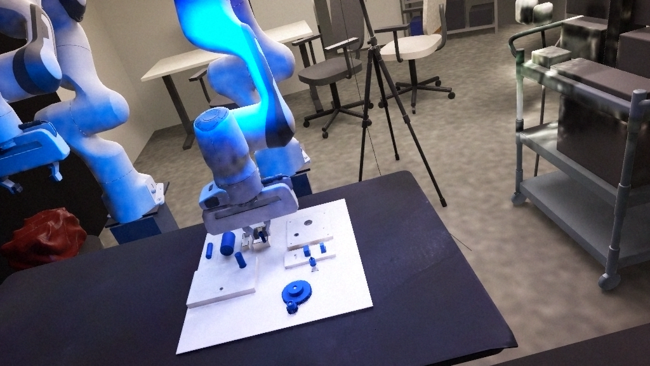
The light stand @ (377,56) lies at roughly 204cm from the camera.
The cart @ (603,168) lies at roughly 140cm from the camera.
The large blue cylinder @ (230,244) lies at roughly 98cm from the camera.
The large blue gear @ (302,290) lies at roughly 81cm from the camera.
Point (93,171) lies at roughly 120cm from the camera.
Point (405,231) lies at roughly 93cm from the camera.
